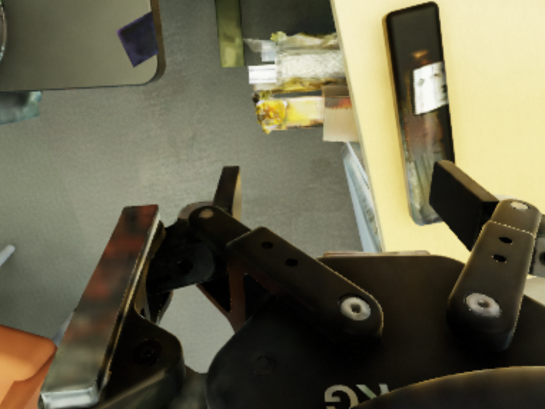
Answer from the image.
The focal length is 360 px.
[request] In terms of distance to the camera, which is greater: the surface at (x=0, y=286) or the long black box located at (x=416, y=27)?
[reply] The surface at (x=0, y=286) is further away.
[request] In terms of distance to the camera, which is greater: the surface at (x=229, y=256) or the surface at (x=50, y=223)?
[reply] The surface at (x=50, y=223) is further away.
[request] In terms of distance to the camera, which is greater: the surface at (x=140, y=152) or the surface at (x=488, y=238)?
[reply] The surface at (x=140, y=152) is further away.
[request] In terms of distance to the camera, which is greater: the surface at (x=326, y=223) or the surface at (x=374, y=178)?
[reply] The surface at (x=326, y=223) is further away.
[request] Find the distance between the surface at (x=374, y=178) and the long black box located at (x=416, y=27). Report lengths in meters.
[reply] They're about 0.146m apart.
